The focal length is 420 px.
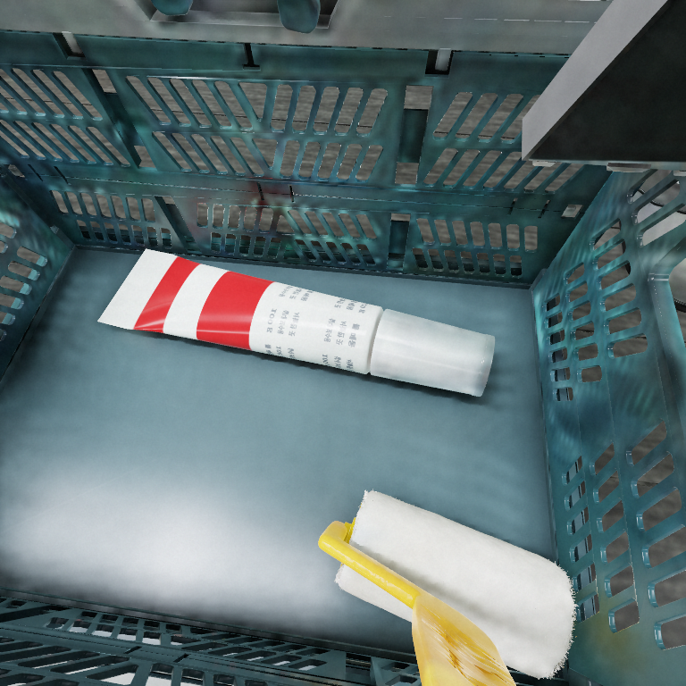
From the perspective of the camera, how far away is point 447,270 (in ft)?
0.779

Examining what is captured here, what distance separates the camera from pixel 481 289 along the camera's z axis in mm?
244

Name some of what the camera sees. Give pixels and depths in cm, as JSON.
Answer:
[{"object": "paint roller", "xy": [498, 606], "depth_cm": 13.9}]

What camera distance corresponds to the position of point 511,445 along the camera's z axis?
20.2 centimetres

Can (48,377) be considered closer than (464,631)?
No

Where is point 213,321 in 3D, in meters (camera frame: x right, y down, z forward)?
(-0.066, -0.011, 0.213)

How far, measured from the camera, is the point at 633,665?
12.3 centimetres

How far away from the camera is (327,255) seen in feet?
0.800

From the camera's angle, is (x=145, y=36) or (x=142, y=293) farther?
(x=142, y=293)

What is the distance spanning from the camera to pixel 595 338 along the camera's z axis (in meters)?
0.164

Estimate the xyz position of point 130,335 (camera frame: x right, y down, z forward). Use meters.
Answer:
(-0.120, -0.004, 0.235)

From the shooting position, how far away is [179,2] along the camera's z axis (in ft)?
0.423

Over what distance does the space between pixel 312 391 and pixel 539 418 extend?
11.5 cm

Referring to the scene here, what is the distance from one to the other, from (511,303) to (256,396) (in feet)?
0.498

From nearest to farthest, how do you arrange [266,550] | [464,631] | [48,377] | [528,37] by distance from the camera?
[464,631]
[528,37]
[266,550]
[48,377]

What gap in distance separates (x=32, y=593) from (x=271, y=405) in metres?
0.125

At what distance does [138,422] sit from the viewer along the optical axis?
0.695ft

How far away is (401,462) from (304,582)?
67 millimetres
